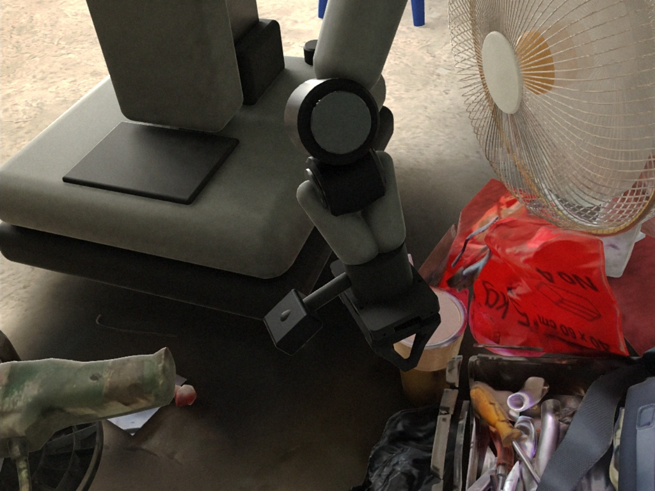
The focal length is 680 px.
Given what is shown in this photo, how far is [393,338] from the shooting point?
23.18 inches

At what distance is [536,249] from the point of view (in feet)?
2.245

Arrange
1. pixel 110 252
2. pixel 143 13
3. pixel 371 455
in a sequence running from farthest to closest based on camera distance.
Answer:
pixel 110 252 > pixel 143 13 > pixel 371 455

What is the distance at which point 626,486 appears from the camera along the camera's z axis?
60.6 cm

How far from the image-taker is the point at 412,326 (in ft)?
1.932

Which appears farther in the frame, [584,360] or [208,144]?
[208,144]

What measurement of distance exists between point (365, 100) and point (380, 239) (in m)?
0.118

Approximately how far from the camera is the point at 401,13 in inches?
19.83

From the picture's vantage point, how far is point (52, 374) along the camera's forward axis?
1.825 ft

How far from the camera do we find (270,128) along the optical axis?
0.981 metres

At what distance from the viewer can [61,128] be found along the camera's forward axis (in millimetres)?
1024

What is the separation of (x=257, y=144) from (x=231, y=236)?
0.180 metres

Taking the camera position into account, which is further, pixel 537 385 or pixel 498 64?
pixel 537 385

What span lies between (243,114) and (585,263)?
1.823 feet

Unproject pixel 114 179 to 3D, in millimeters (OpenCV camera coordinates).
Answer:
(-284, -88, 902)

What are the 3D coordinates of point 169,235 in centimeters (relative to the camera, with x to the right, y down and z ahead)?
(-20.1, -1.3, 85.7)

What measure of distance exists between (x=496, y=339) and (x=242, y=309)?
0.325m
